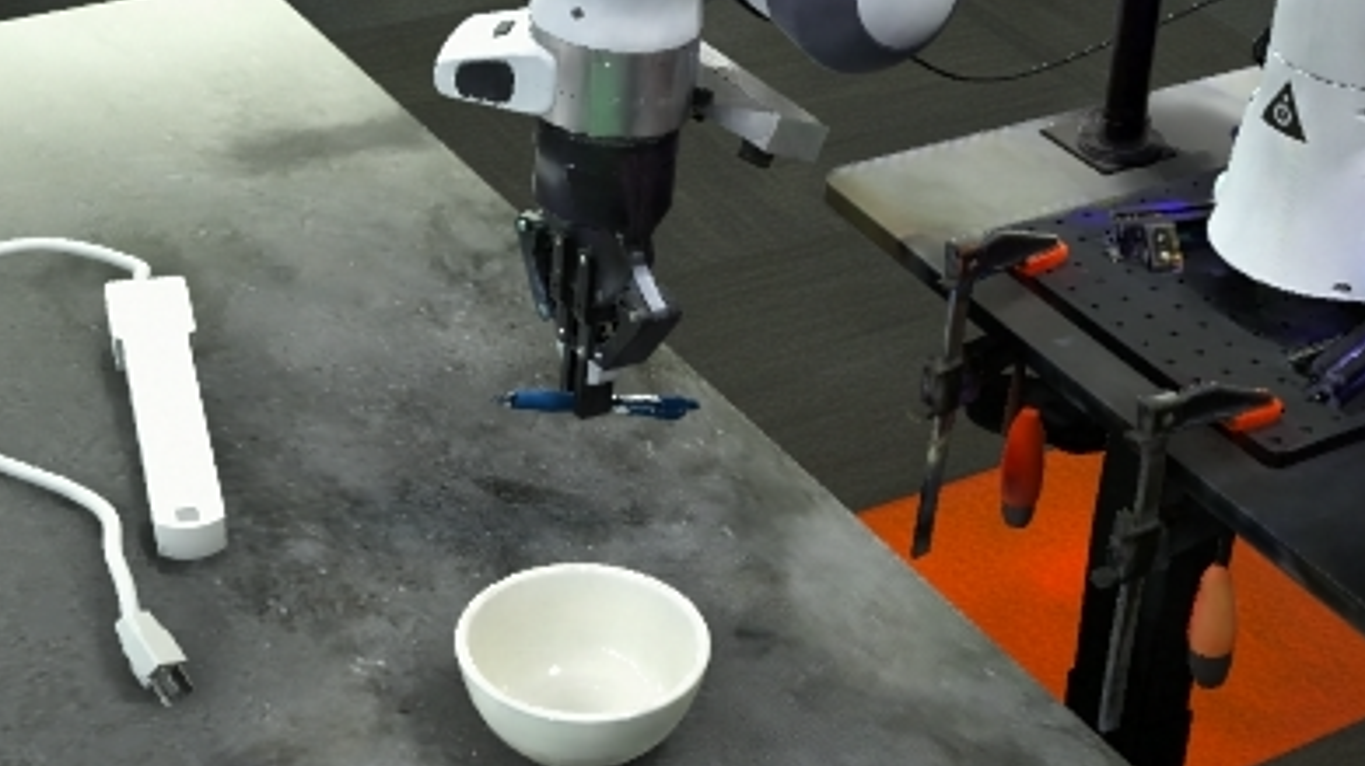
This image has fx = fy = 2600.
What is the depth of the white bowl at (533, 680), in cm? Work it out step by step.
Physical size ≈ 13.0 cm
Edge pixels: (462, 614), (686, 709)
Apparent size = √((686 - 462)² + (709 - 614)²) = 243 px
Depth = focal length × physical size / apparent size = 2600 × 13.0 / 243 = 139.1 cm
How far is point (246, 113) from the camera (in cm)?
191.9
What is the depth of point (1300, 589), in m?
3.205
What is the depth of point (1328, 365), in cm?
163.2
